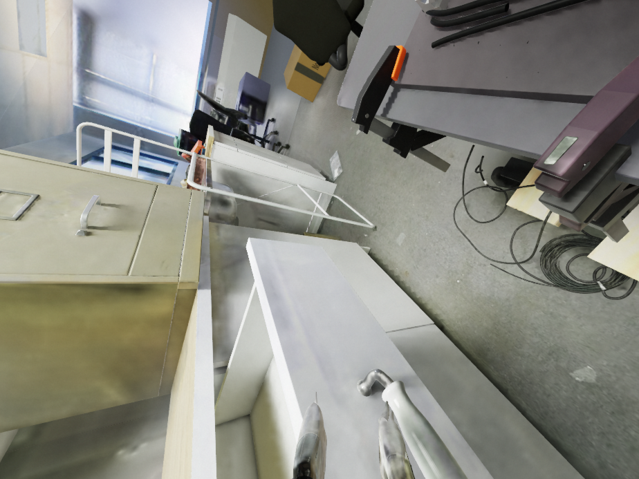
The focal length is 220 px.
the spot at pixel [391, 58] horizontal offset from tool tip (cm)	5.5 right
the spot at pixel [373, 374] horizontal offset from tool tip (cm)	1.9 right
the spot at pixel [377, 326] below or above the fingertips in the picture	above
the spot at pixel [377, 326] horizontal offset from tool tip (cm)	3.5 right
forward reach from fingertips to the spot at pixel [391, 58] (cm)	14.3
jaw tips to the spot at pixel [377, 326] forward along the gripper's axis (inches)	5.5
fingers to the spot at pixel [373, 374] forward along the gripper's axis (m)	0.051
